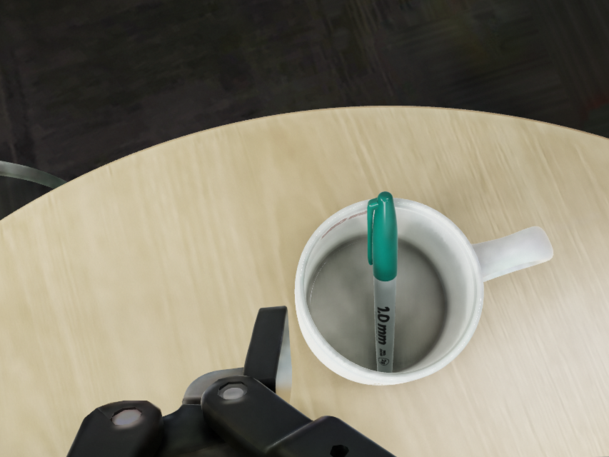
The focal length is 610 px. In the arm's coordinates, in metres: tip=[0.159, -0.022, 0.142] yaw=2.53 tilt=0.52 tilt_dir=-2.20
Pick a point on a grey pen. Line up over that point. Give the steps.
Grey pen: pixel (380, 288)
Going straight down, the gripper lands at: (389, 334)
Offset right in the picture ≈ -0.006 m
Offset up in the picture ≈ 0.023 m
Picture right, in the arm's axes = (cos(yaw), sin(yaw)) = (cos(2.53), sin(2.53)) = (-0.819, 0.574)
Picture up, in the arm's axes = (-sin(yaw), cos(yaw)) = (-0.574, -0.819)
Move = offset right * picture right + offset up * picture up = -0.006 * (-0.819, 0.574) + 0.023 * (-0.574, -0.819) = (-0.008, -0.022) m
Target = tip + move = (0.159, -0.022) + (-0.008, -0.022) = (0.151, -0.044) m
Distance to move = sqrt((-0.008)^2 + (-0.022)^2) = 0.023 m
Lined up before moving (within 0.02 m)? 0.023 >= 0.02, so no
